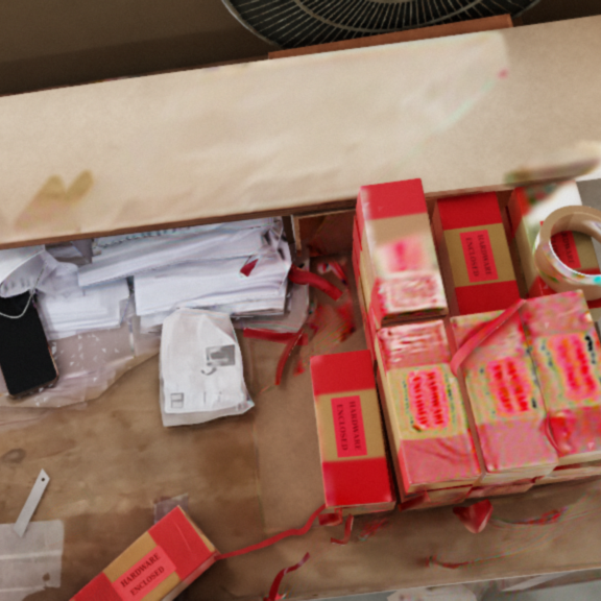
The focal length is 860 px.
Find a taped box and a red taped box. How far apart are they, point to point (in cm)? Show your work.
Taped box: at (479, 278), depth ≈ 112.4 cm
Red taped box: at (171, 572), depth ≈ 109.8 cm
Gap in the image plane ≈ 54.9 cm
Depth gap = 112.4 − 109.8 = 2.6 cm
Straight-line distance = √(gap in the image plane² + depth gap²) = √(54.9² + 2.6²) = 55.0 cm
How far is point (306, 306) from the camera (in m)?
1.264
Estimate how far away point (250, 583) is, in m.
1.143
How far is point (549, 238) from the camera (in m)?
1.076
